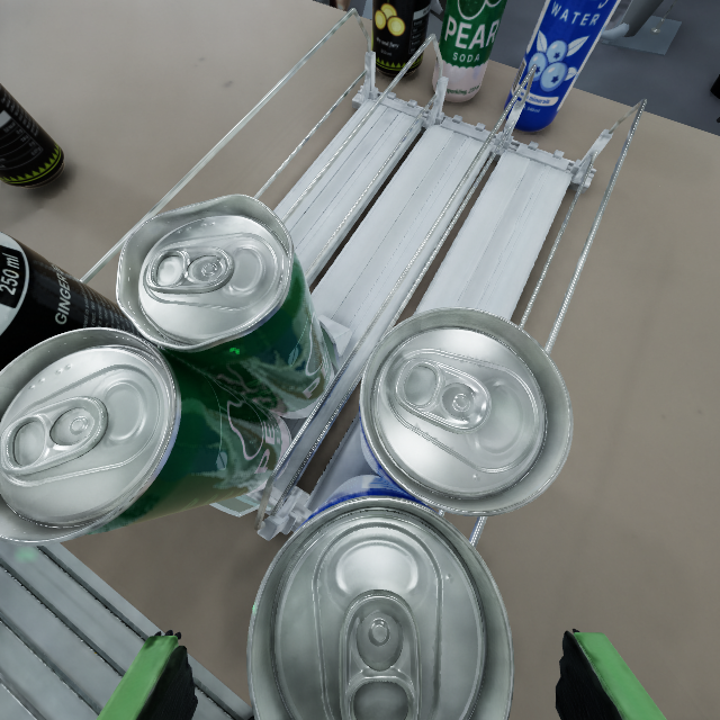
Which is farther from the spot the photo was taken from, the spot at (441, 271) or the spot at (14, 623)?
=> The spot at (14, 623)
Of the green can at (206, 272) and the spot at (243, 621), which sits deeper in the scene?
=> The spot at (243, 621)
Which one's further back, the white can rack at (372, 253) or the water can at (453, 371)?
=> The white can rack
Checking: how far is the spot at (658, 158) from my camera right now?
=> 11.6 inches
Distance of the spot at (681, 649) from the lens?
=> 6.6 inches
Quick one: the spot at (582, 287) nearer the lens than the spot at (360, 627)? Write 1 for yes and 0 for no.
=> 0
how far is it the spot at (658, 158) to the white can rack at (372, 253)
=> 12.1 inches
If you measured straight from the water can at (453, 371) to the green can at (206, 272) with a ruler, what would you get?
=> 3.0 inches
